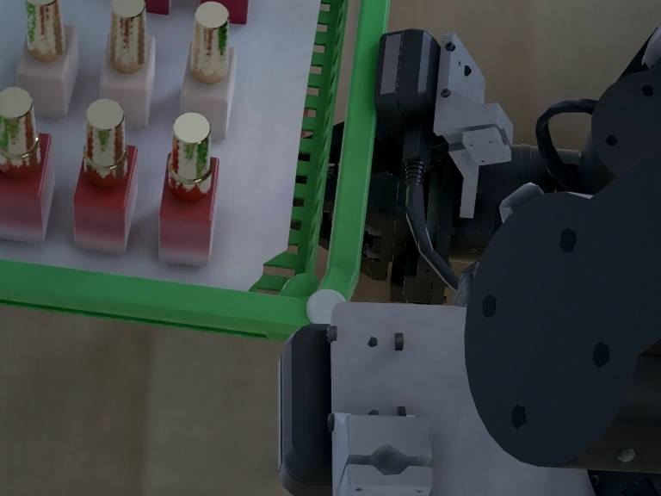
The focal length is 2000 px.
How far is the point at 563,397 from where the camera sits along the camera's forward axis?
1.326ft

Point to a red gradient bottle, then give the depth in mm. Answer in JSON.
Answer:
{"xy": [188, 246], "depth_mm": 831}

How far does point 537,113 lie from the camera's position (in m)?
1.041

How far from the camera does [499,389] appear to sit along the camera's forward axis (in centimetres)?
42.2

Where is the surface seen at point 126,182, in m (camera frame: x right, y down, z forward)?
(-0.083, -0.027, 0.818)

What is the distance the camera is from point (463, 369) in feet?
1.634

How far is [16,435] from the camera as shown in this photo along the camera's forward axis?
36.69 inches

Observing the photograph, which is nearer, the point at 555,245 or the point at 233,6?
the point at 555,245

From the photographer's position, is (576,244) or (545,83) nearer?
(576,244)

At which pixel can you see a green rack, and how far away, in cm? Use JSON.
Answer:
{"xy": [21, 293], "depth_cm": 78.9}

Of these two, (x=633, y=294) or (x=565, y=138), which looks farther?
(x=565, y=138)

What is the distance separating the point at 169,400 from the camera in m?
0.946

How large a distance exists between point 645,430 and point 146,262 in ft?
1.543

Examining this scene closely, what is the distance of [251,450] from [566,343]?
545 millimetres

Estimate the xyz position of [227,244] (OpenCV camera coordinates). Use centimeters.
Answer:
(-4.4, -0.1, 85.2)

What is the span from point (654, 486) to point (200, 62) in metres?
0.402

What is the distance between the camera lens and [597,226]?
401mm

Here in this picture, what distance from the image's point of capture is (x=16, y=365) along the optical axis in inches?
37.36
